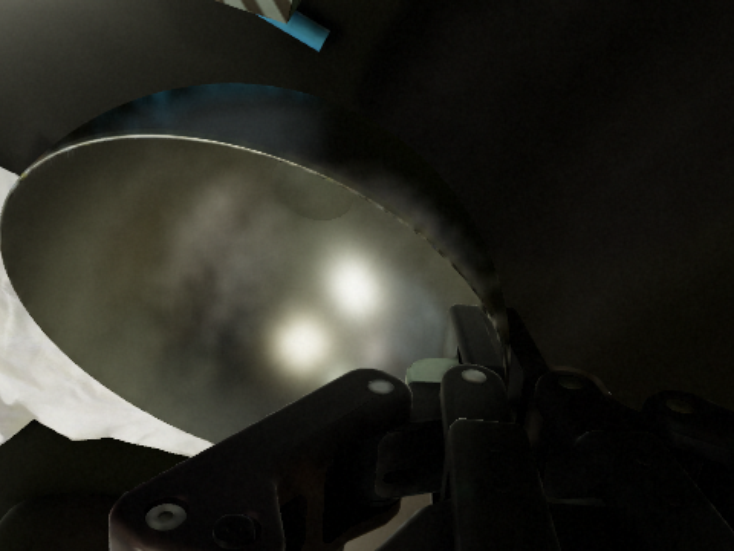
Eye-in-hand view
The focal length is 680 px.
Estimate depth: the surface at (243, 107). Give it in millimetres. approx. 122 mm
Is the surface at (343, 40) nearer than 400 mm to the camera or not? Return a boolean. true
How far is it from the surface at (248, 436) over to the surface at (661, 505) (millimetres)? approx. 59 mm
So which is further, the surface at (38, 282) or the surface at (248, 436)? the surface at (38, 282)
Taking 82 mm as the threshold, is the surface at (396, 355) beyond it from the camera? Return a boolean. true
